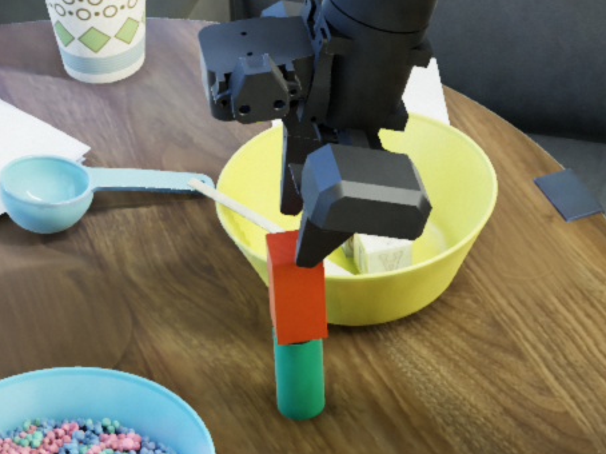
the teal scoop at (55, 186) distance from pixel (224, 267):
0.14 m
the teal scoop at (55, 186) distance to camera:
1.55 m
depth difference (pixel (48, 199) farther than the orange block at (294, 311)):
0.23 m
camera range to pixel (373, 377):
1.40 m
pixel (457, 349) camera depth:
1.42 m
